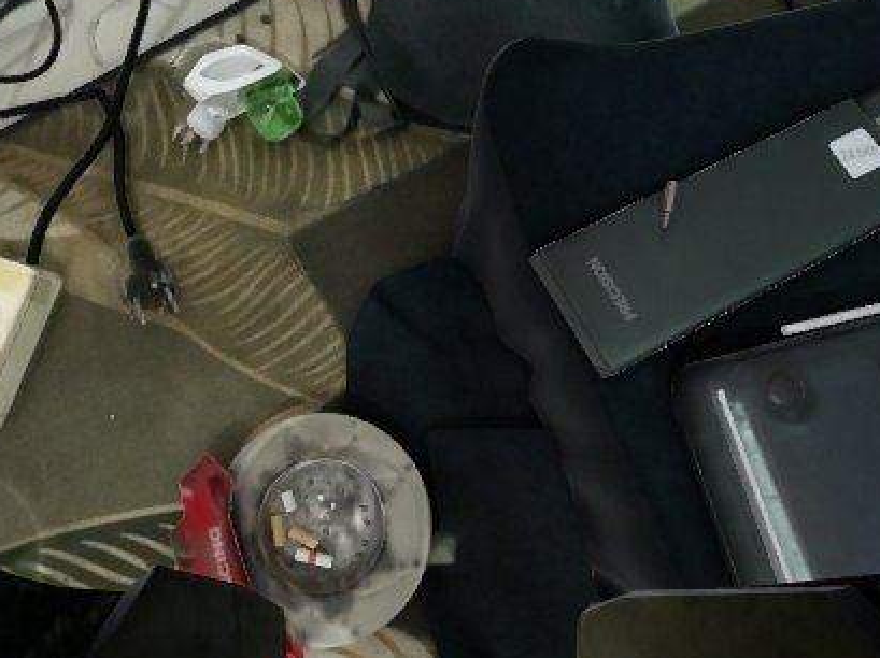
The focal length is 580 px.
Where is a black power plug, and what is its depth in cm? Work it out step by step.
Location: (151, 282)
Edges: (133, 240), (156, 309)
Span in pixels = sqrt((156 - 133)**2 + (309 - 240)**2) = 73 px
True span ~ 5.6 cm
Distance = focal length * true span / span in pixels = 580 * 5.6 / 73 = 44.5 cm
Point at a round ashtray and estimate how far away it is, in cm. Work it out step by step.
Location: (319, 605)
Edges: (234, 457), (402, 608)
Span in pixels = sqrt((402 - 234)**2 + (608 - 457)**2) = 226 px
True span ~ 14.2 cm
Distance = focal length * true span / span in pixels = 580 * 14.2 / 226 = 36.4 cm
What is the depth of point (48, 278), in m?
0.431
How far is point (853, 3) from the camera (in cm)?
28.1
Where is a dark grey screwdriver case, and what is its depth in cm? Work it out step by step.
Location: (846, 153)
Edges: (756, 144), (821, 262)
Span in pixels = sqrt((821 - 756)**2 + (262 - 144)**2) = 135 px
True span ~ 5.6 cm
Distance = focal length * true span / span in pixels = 580 * 5.6 / 135 = 24.1 cm
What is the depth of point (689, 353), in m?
0.243
